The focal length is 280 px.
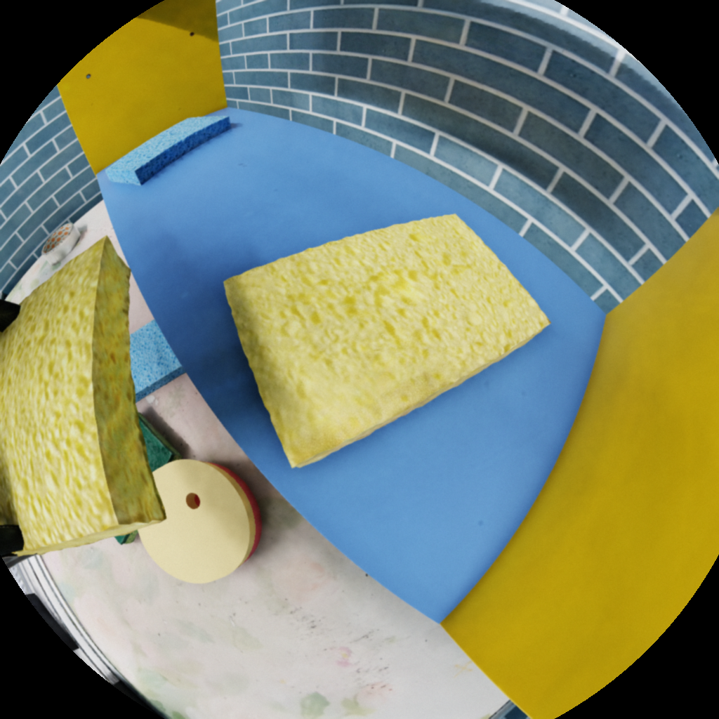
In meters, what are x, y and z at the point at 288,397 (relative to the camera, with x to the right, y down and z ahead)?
(-0.021, 0.012, 0.083)

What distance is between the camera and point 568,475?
0.08 meters

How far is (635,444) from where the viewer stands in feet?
0.19

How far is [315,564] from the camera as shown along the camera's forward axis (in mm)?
188

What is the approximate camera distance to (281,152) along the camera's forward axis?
0.580 feet

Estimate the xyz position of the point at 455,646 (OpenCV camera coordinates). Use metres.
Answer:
(0.090, 0.269, 0.154)

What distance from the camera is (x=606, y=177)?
0.16 m

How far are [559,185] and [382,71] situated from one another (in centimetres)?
26.6

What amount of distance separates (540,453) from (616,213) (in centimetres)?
28.4

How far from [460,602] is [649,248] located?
0.35 metres

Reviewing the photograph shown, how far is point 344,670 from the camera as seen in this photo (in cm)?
14.1

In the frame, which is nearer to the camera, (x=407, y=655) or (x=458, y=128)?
(x=407, y=655)

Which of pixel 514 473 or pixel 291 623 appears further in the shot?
pixel 291 623

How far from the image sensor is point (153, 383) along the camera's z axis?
222mm

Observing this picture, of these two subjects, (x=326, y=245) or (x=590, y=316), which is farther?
(x=590, y=316)

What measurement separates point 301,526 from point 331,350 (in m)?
0.18

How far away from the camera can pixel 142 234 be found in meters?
0.13
